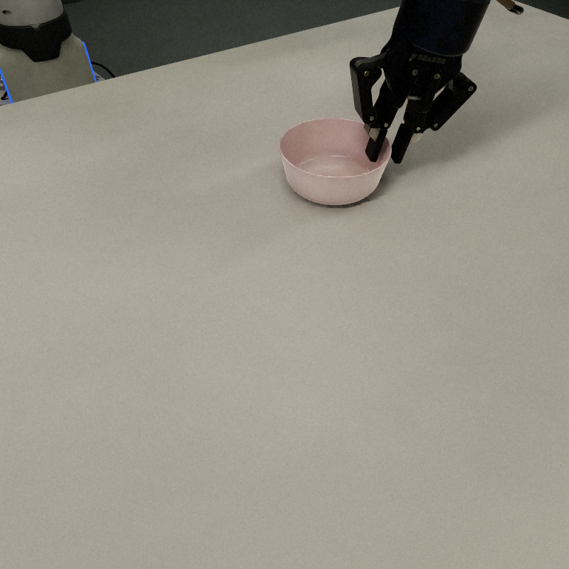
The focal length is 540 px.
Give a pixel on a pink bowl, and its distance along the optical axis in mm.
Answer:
(340,164), 627 mm

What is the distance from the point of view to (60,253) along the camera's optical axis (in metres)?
0.521

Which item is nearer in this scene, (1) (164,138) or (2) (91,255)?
(2) (91,255)

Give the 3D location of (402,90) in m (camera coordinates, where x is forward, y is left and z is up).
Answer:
(0.527, -0.115, 0.188)

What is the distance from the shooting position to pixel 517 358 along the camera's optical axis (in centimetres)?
43.5

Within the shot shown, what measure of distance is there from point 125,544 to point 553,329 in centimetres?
36.7

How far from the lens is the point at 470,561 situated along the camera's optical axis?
326 mm

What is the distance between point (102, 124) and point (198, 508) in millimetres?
523

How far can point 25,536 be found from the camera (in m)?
0.335

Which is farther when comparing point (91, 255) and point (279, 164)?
point (279, 164)

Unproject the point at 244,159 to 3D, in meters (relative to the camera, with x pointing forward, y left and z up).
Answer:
(0.639, 0.048, 0.147)

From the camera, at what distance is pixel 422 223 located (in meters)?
0.556

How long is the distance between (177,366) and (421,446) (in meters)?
0.192

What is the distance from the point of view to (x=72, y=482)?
0.360 m

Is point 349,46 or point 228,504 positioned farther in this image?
point 349,46

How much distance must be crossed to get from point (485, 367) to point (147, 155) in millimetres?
445

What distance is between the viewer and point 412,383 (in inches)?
16.42

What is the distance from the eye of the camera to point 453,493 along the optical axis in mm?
356
